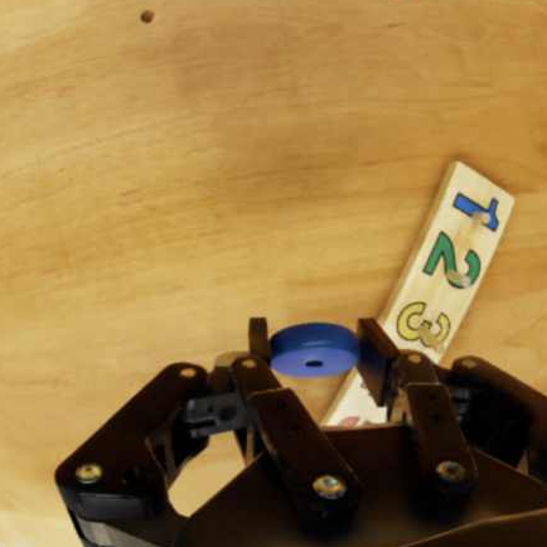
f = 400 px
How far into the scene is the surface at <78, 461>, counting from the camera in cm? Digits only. 7.1
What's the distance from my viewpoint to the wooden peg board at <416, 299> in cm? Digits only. 24.0
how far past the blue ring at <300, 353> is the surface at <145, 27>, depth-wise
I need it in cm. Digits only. 5.2
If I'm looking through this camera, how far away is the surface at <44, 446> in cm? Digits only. 26.1
